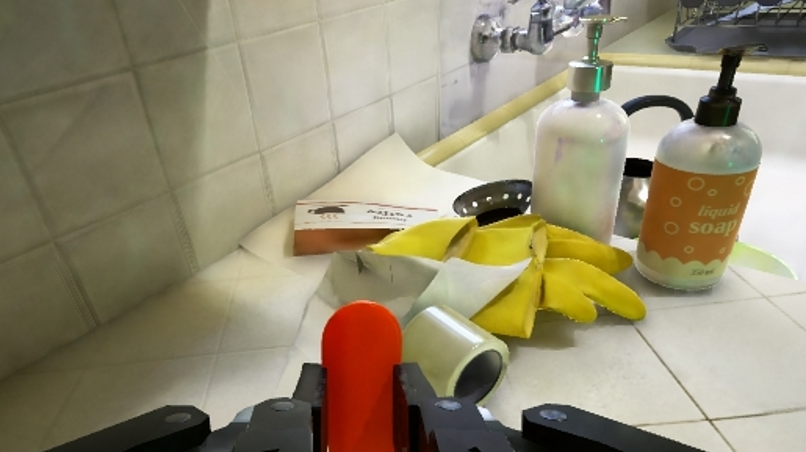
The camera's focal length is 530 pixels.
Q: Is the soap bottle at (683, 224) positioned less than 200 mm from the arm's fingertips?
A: No
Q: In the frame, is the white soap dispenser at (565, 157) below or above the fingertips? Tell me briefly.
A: The white soap dispenser at (565, 157) appears above the fingertips in the frame.
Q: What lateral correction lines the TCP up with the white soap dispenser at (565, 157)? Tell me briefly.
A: Close to 174 mm right.
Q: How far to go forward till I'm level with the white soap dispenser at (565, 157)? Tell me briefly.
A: Something like 293 mm.
